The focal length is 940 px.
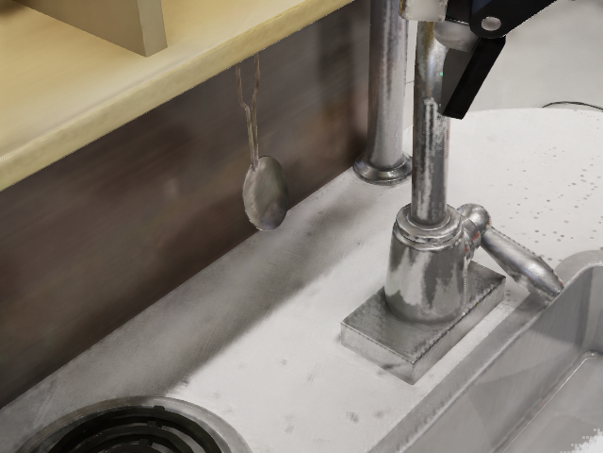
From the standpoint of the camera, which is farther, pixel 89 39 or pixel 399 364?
pixel 399 364

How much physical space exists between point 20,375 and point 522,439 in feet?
0.95

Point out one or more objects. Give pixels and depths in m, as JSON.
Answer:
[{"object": "grey metal disc", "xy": [266, 194], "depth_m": 0.521}, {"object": "tap lever", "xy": [473, 218], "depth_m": 0.540}]

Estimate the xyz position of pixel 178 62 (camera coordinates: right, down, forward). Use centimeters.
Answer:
(-3.8, -5.0, 28.9)

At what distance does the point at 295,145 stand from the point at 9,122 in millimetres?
364

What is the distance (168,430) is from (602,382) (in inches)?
11.13

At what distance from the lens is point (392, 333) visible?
0.52 meters

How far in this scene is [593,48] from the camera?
78.53 inches

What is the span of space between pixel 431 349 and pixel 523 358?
69 millimetres

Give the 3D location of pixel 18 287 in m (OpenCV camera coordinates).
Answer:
(-0.146, 0.031, 0.487)

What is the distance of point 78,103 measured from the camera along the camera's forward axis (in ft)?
0.89

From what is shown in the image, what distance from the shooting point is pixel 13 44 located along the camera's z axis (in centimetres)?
30.5

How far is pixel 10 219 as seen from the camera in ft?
1.53

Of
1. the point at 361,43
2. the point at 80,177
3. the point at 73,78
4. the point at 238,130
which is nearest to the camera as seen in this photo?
the point at 73,78

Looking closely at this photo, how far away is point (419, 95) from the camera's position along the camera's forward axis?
0.45 metres

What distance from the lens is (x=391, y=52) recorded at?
0.60m

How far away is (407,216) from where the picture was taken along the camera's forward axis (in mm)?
504

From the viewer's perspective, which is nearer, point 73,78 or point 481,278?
point 73,78
